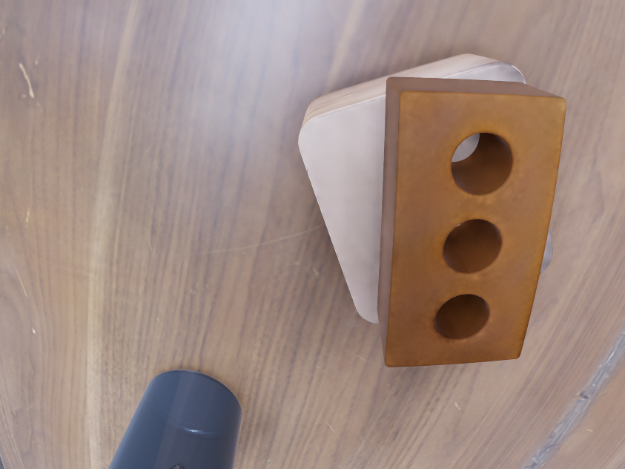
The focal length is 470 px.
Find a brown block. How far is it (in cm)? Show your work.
Location: (440, 286)
Endpoints: (381, 221), (549, 228)
Size in the image = √((549 - 381)² + (228 - 221)²) = 168 px
Physical size ≈ 6.0 cm
Depth = focal length × physical size / size in the image = 470 × 6.0 / 168 = 16.8 cm
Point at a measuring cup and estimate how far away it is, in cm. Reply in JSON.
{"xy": [167, 441], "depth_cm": 21.5}
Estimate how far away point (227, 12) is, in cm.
21.1
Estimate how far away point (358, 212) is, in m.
0.187
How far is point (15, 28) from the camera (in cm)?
20.8
